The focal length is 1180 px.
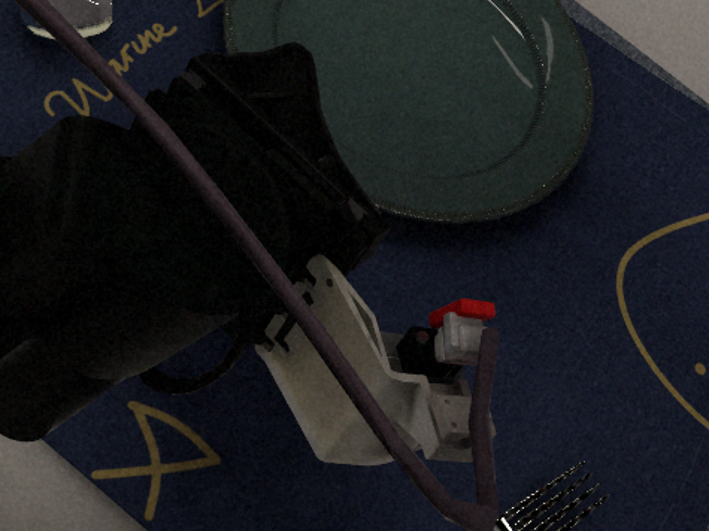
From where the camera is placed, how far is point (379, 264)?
0.614m

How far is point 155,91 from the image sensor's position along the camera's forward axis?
43.7cm

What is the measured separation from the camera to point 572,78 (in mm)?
687

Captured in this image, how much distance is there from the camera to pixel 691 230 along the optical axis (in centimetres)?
69.2

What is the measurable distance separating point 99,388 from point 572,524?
0.922 feet

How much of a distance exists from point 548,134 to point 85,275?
0.404m

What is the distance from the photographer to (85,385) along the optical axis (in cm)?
36.5

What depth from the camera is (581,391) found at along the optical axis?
2.034 feet

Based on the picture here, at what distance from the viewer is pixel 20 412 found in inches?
14.30

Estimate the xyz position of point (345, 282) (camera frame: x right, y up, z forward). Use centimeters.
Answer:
(-0.3, -0.6, 42.1)

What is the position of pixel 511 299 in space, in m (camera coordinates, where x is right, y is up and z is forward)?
(0.083, -0.017, 0.631)

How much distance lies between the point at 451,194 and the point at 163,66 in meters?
0.168

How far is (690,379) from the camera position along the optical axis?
0.645m

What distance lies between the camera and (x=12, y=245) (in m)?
0.306

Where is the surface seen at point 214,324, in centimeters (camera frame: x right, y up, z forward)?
(-3.7, -1.5, 31.7)
